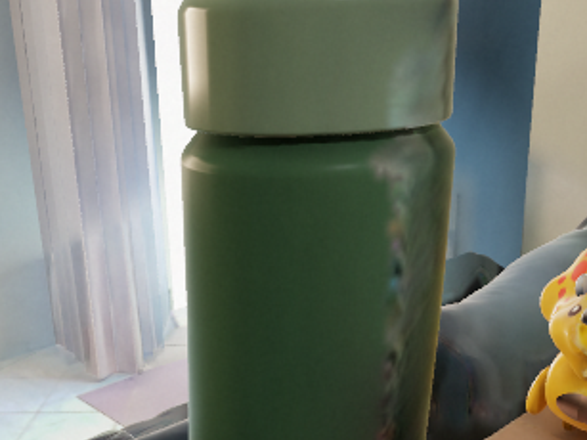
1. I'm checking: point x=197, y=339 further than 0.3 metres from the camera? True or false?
False.
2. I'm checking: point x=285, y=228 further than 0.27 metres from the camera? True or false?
False.
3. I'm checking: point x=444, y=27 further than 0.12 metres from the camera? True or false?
True.
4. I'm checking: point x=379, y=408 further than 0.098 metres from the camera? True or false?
True.
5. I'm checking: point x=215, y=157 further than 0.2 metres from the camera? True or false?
False.
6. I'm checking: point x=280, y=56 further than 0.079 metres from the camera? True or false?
True.
